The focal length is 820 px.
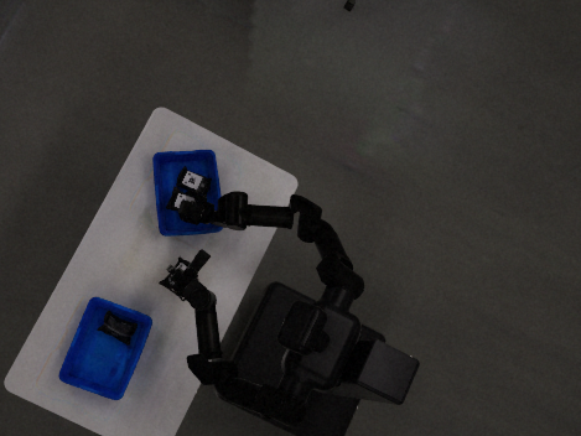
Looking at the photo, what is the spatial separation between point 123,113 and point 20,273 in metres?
0.884

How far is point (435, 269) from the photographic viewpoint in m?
4.125

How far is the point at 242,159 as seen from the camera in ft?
10.658

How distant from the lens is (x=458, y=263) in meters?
4.155

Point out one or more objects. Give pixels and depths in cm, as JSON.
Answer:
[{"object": "black packet", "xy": [200, 186], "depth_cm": 315.2}, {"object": "blue tray", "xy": [112, 363], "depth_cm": 302.7}]

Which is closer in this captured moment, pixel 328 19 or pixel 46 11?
pixel 46 11

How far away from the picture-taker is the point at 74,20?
3.979m

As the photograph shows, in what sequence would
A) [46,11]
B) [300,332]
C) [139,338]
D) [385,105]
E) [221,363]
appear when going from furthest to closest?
[385,105]
[46,11]
[139,338]
[221,363]
[300,332]

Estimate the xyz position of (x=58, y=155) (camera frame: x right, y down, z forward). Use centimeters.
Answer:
(-108.0, -29.2, 386.0)

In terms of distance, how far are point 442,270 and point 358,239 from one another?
0.462 meters

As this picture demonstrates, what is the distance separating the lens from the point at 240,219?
2.840 metres

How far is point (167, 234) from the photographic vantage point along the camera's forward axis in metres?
3.064

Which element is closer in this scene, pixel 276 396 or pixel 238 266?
pixel 276 396

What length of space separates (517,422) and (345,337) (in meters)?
1.919

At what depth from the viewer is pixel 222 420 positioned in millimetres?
3804

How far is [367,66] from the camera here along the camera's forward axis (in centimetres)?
423.5

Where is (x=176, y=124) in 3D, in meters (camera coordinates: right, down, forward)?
(-0.445, -0.365, 3.221)

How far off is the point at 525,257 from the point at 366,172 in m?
0.946
